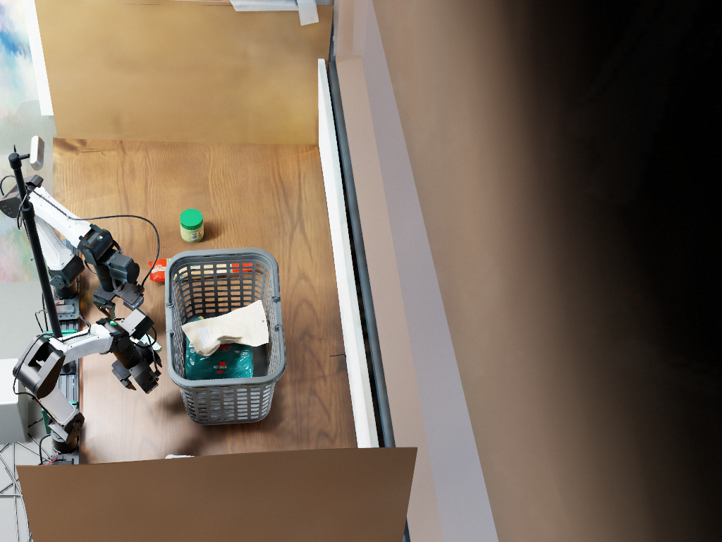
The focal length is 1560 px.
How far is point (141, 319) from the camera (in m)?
4.002
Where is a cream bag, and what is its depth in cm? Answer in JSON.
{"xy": [253, 332], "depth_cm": 420.9}
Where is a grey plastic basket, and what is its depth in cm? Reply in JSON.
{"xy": [203, 404], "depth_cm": 420.9}
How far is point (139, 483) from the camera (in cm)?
328.0
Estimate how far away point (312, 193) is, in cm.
471.4
